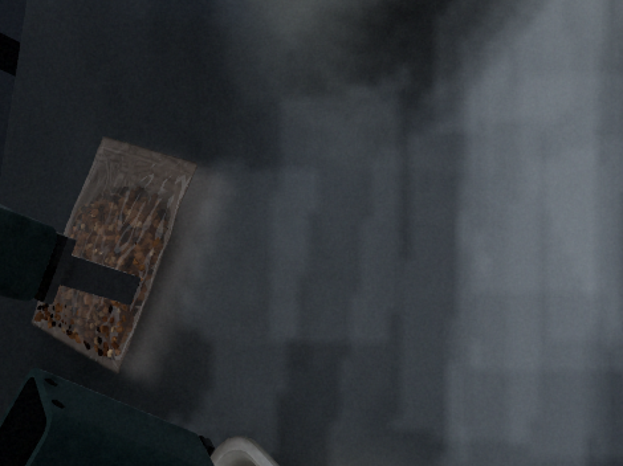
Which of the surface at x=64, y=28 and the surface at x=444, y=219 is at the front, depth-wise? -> surface at x=444, y=219
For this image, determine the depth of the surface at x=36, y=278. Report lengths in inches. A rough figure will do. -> 21
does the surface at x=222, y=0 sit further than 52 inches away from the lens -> nope
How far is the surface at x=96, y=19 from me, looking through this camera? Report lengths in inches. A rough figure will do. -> 30
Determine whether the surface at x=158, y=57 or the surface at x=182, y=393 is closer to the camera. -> surface at x=182, y=393
